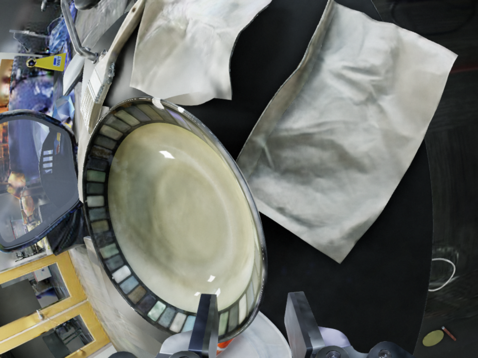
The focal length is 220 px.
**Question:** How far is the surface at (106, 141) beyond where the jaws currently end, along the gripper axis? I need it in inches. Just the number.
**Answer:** 3

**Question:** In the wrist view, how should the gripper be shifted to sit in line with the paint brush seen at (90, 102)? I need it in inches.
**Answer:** left 8; up 6

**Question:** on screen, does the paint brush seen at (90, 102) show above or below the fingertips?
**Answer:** Above

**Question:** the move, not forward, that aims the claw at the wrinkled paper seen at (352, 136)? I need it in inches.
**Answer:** right 3; up 3

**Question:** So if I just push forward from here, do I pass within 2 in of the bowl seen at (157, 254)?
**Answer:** No

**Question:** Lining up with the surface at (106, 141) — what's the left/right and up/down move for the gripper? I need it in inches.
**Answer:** left 5; up 3

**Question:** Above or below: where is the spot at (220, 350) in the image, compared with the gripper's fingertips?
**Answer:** Below

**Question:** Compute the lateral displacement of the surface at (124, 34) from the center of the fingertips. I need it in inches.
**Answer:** left 6

